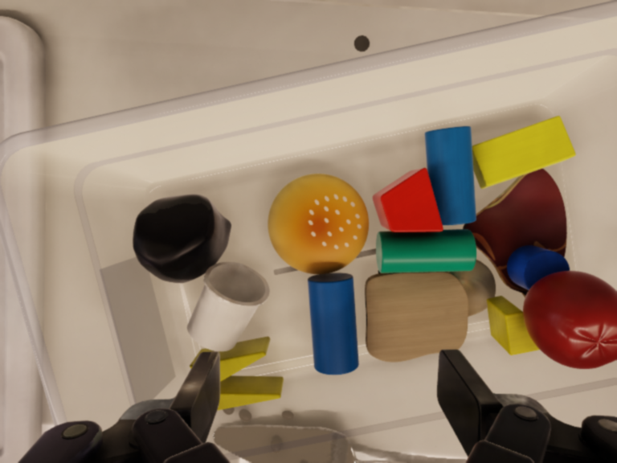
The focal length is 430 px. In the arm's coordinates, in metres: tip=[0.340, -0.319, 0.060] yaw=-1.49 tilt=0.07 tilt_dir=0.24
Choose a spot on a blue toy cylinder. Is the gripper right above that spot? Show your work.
Blue toy cylinder: at (343, 348)
Going straight down, the gripper lands at: (323, 294)
Gap right in the image ≈ 0.013 m
Gap up in the image ≈ -0.035 m
Image right, in the arm's axes = (cos(yaw), sin(yaw)) = (cos(-1.49), sin(-1.49)) = (0.081, -0.997)
Image up, in the arm's axes = (-sin(yaw), cos(yaw)) = (0.997, 0.081)
Move = gap right · image right + gap up · image up = 0.013 · (0.081, -0.997) + (-0.035) · (0.997, 0.081) = (-0.034, -0.016) m
Target = tip + move = (0.340, -0.319) + (-0.034, -0.016) = (0.306, -0.335) m
Distance to move = √((-0.034)² + (-0.016)²) = 0.038 m
Lined up (within 0.02 m)? 0.038 ≥ 0.02, so no
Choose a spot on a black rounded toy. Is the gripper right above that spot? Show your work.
Black rounded toy: at (165, 250)
Going straight down, the gripper lands at: (323, 294)
Gap right in the image ≈ -0.091 m
Gap up in the image ≈ 0.032 m
Image right, in the arm's axes = (cos(yaw), sin(yaw)) = (cos(-1.49), sin(-1.49)) = (0.081, -0.997)
Image up, in the arm's axes = (-sin(yaw), cos(yaw)) = (0.997, 0.081)
Move = gap right · image right + gap up · image up = -0.091 · (0.081, -0.997) + 0.032 · (0.997, 0.081) = (0.025, 0.093) m
Target = tip + move = (0.340, -0.319) + (0.025, 0.093) = (0.365, -0.226) m
Distance to move = √(0.025² + 0.093²) = 0.096 m
Lined up (within 0.02 m)? 0.096 ≥ 0.02, so no
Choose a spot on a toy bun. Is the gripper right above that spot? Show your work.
Toy bun: at (333, 231)
Going straight down, the gripper lands at: (323, 294)
Gap right in the image ≈ 0.007 m
Gap up in the image ≈ 0.039 m
Image right, in the arm's axes = (cos(yaw), sin(yaw)) = (cos(-1.49), sin(-1.49)) = (0.081, -0.997)
Image up, in the arm's axes = (-sin(yaw), cos(yaw)) = (0.997, 0.081)
Move = gap right · image right + gap up · image up = 0.007 · (0.081, -0.997) + 0.039 · (0.997, 0.081) = (0.039, -0.004) m
Target = tip + move = (0.340, -0.319) + (0.039, -0.004) = (0.379, -0.323) m
Distance to move = √(0.039² + (-0.004)²) = 0.039 m
Lined up (within 0.02 m)? 0.039 ≥ 0.02, so no
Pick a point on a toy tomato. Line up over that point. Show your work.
Toy tomato: at (586, 312)
Going straight down, the gripper lands at: (323, 294)
Gap right in the image ≈ 0.139 m
Gap up in the image ≈ 0.002 m
Image right, in the arm's axes = (cos(yaw), sin(yaw)) = (cos(-1.49), sin(-1.49)) = (0.081, -0.997)
Image up, in the arm's axes = (-sin(yaw), cos(yaw)) = (0.997, 0.081)
Move = gap right · image right + gap up · image up = 0.139 · (0.081, -0.997) + 0.002 · (0.997, 0.081) = (0.013, -0.138) m
Target = tip + move = (0.340, -0.319) + (0.013, -0.138) = (0.353, -0.457) m
Distance to move = √(0.013² + (-0.138)²) = 0.139 m
Lined up to begin with (within 0.02 m)? 0.139 ≥ 0.02, so no
